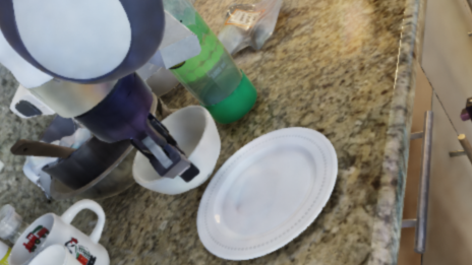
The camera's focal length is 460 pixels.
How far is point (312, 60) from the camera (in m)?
0.686
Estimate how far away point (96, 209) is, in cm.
65.6
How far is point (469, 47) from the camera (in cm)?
96.5
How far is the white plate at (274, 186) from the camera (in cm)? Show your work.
True size ≈ 18.7 cm
Opposite edges: (209, 251), (324, 136)
Size in pixels = √((324 − 209)² + (251 − 136)²) = 163 px
Depth = focal length × true size / size in pixels = 460 × 18.7 / 163 = 52.8 cm
